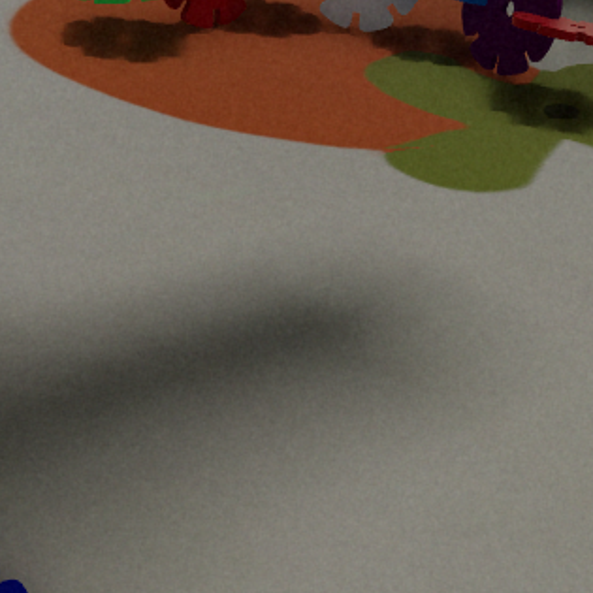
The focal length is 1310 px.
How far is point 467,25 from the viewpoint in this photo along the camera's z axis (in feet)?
1.170

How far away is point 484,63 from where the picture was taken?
0.353 metres

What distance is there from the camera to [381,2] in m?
0.364

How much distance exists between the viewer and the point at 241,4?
0.359 metres

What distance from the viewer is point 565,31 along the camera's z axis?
31.3 cm

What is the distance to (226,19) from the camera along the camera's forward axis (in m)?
0.357
